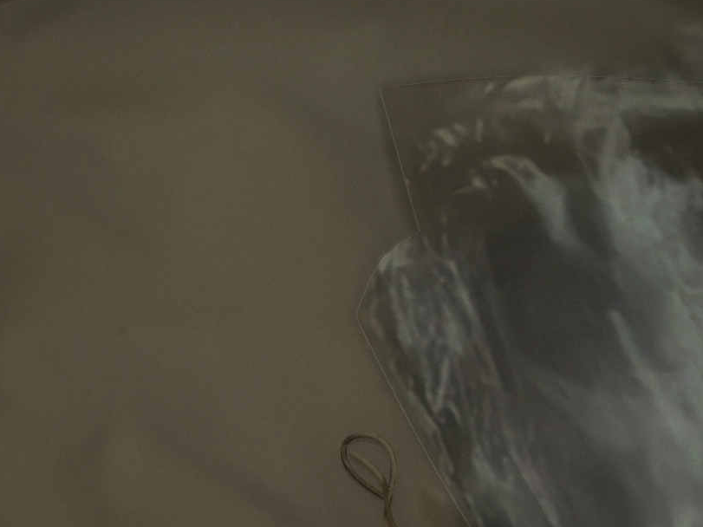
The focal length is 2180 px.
Input: Could you estimate how far the tan rubber band located at <385, 496> is from the camera? Give it in centimeters.
Output: 60.9
Input: Could you estimate how far the surface at <402, 153> is from the camera? Give it in centimeters.
Output: 65.3
Input: Could you estimate how far the surface at <532, 208> is from the camera? Give it in centimeters.
Output: 63.8
